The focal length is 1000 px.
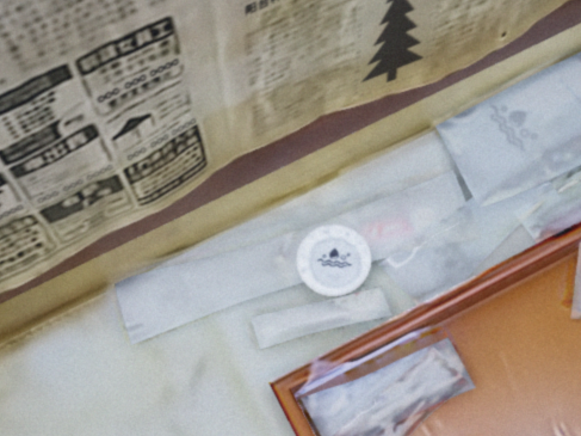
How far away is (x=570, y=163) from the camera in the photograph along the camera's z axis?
0.571 m

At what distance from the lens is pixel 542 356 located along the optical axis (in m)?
0.547

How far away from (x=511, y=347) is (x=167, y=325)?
193mm

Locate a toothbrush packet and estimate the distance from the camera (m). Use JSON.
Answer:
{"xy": [247, 278], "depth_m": 0.567}

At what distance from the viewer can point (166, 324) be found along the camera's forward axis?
562 millimetres

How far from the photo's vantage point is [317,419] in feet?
1.748

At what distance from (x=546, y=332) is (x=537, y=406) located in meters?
0.042

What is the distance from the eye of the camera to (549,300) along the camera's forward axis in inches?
22.02

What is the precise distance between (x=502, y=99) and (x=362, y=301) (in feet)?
0.500

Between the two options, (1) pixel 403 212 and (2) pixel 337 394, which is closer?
(2) pixel 337 394

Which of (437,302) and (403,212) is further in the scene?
(403,212)

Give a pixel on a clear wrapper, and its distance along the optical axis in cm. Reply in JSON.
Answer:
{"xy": [371, 431], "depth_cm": 52.8}

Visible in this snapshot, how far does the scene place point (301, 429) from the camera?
0.517 m

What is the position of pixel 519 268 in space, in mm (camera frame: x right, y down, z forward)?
(125, 27, 545)

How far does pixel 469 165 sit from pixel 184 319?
18.8cm

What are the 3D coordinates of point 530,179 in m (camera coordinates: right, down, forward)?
(0.137, -0.022, 0.571)

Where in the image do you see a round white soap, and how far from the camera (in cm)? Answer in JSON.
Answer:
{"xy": [319, 258], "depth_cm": 56.6}

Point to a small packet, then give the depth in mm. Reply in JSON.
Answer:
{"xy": [317, 314], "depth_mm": 558}

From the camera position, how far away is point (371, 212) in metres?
0.578

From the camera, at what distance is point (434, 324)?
55.5 cm
